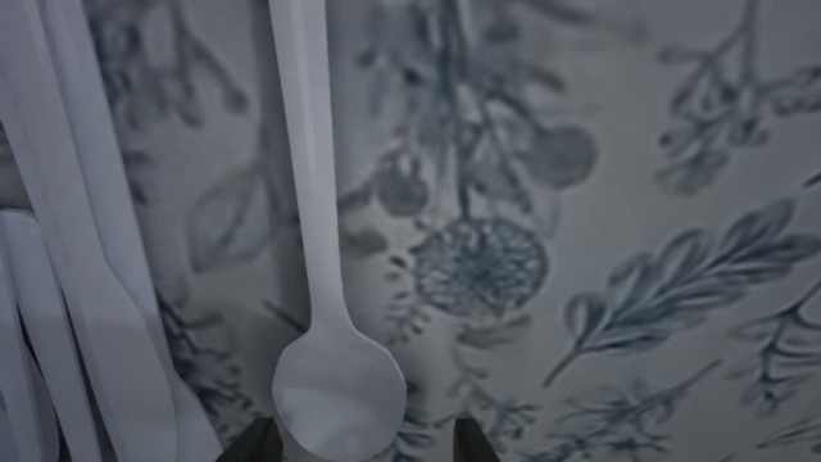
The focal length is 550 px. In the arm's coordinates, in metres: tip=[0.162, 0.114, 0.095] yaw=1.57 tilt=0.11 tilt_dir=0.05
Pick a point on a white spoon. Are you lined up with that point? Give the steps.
White spoon: pixel (358, 380)
Going straight down, the gripper lands at: (368, 411)
Gap right in the image ~ -0.003 m
Gap up in the image ~ 0.010 m
Image right, in the arm's axes = (cos(yaw), sin(yaw)) = (cos(1.57), sin(1.57)) = (0.001, 1.000)
Image up, in the arm's axes = (-sin(yaw), cos(yaw)) = (-1.000, 0.001)
Move = gap right * image right + gap up * image up = -0.003 * (0.001, 1.000) + 0.010 * (-1.000, 0.001) = (-0.010, -0.003) m
Target = tip + move = (0.162, 0.114) + (-0.010, -0.003) = (0.152, 0.111) m
Distance to move = sqrt((-0.010)**2 + (-0.003)**2) = 0.010 m
Lined up (within 0.02 m)? 0.010 < 0.02, so yes
